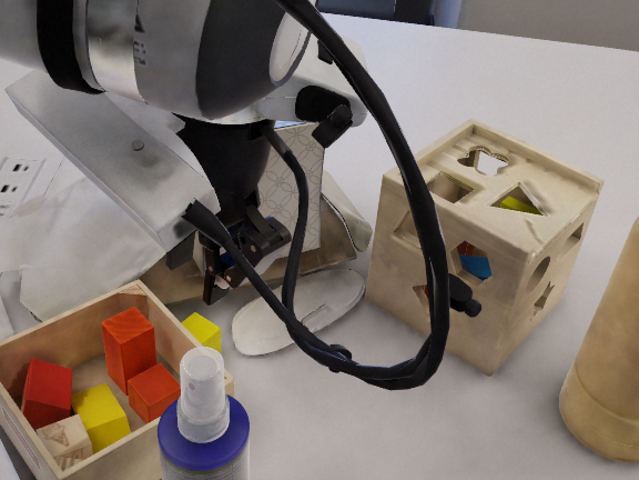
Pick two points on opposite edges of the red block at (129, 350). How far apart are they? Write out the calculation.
Actual span ≈ 3.9 cm
Opposite edges: (105, 354), (155, 347)
Span in the image = sqrt((155 - 105)^2 + (354 - 347)^2) = 50 px
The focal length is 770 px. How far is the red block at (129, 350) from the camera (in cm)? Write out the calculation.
Depth = focal length * actual span / span in the image = 770 * 3.9 / 50 = 60.1 cm
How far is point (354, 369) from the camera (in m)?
0.323
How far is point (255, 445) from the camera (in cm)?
58.0
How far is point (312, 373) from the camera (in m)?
0.640
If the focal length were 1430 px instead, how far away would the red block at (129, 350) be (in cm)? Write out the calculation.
Depth = focal length * actual span / span in the image = 1430 * 3.9 / 50 = 111.5 cm
